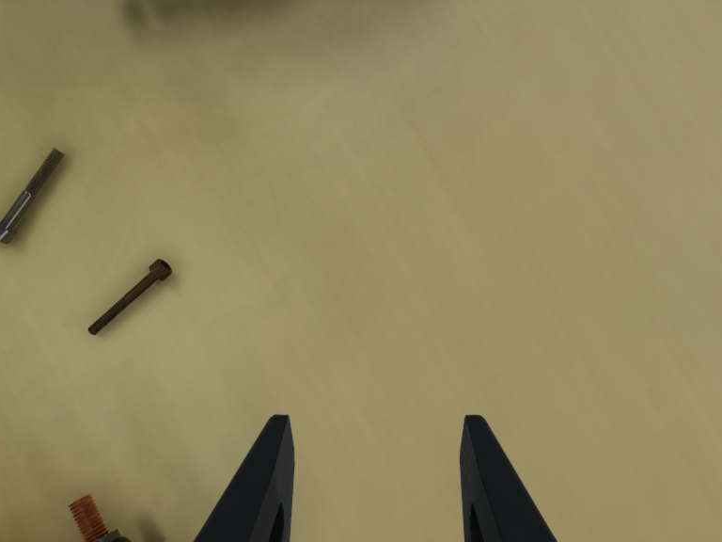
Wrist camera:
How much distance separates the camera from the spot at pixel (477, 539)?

10.5 centimeters from the camera.

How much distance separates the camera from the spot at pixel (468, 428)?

10.8 centimeters from the camera.

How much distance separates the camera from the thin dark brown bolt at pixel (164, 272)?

22.5 centimeters from the camera.

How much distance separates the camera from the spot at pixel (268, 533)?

9.6 centimeters from the camera.

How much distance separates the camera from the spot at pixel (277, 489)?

10.2 centimeters from the camera.

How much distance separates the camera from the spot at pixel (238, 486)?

9.4 centimeters from the camera.

